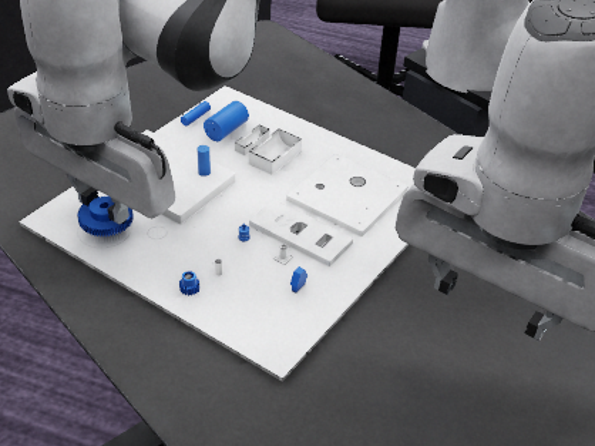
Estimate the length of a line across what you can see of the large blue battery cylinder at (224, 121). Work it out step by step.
Real span ≈ 6.7 cm
Endpoints: (206, 135), (246, 105)
Span in pixels = √((246 − 206)² + (135 − 105)²) = 50 px
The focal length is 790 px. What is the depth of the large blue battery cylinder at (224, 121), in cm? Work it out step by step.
Depth = focal length × real span / span in pixels = 790 × 6.7 / 50 = 105.9 cm
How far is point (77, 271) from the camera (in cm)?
88.6
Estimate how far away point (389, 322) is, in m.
0.850
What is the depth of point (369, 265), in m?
0.900
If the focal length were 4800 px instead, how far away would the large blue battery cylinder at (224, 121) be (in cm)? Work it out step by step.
Depth = focal length × real span / span in pixels = 4800 × 6.7 / 50 = 643.2 cm
